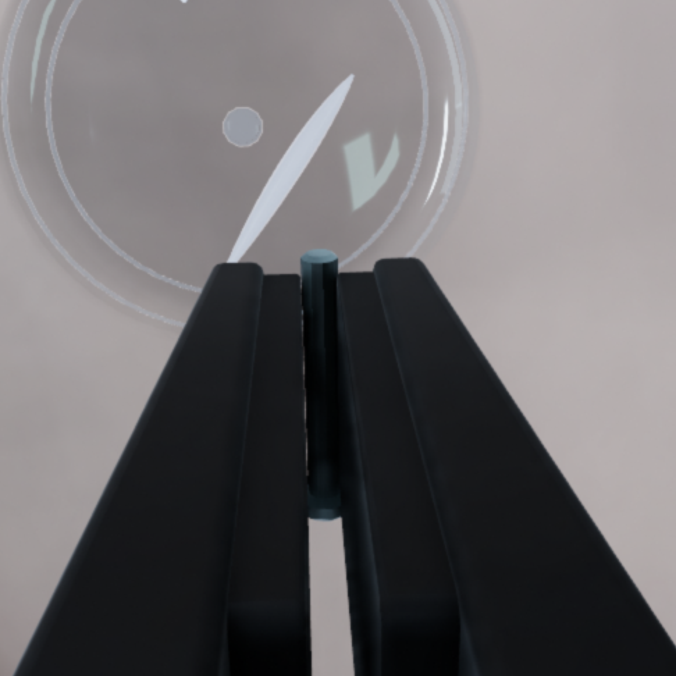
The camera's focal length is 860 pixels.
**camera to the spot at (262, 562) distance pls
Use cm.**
3.6 centimeters.

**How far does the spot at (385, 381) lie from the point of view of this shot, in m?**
0.051 meters.

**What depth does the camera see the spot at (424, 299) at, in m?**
0.061 meters.

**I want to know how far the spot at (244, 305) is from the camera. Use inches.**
2.4 inches.

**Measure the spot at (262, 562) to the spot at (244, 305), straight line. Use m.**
0.028 meters.

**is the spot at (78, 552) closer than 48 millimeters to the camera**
Yes.

